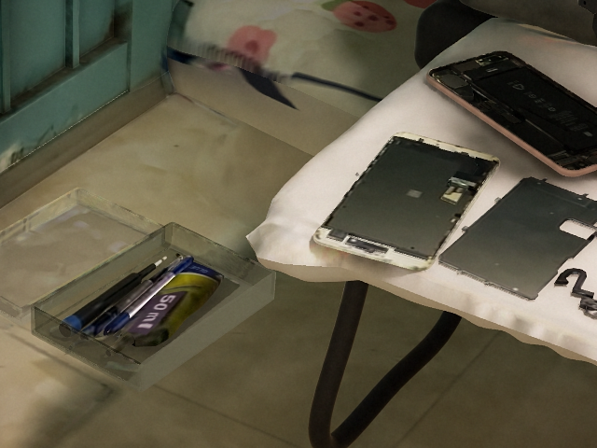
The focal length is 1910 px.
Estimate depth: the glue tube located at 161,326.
Estimated at 1.49 metres.
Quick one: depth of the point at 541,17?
The point at 541,17 sits about 1.51 metres away.
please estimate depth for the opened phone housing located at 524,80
Depth: 1.38 metres.
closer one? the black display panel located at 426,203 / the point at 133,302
It looks like the black display panel located at 426,203 is nearer.
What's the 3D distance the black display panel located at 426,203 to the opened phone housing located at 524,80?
Estimated: 0.19 metres.
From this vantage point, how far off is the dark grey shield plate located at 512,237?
I'd say 1.21 metres.
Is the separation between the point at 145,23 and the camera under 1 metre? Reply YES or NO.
NO
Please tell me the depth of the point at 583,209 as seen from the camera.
Around 1.24 metres.
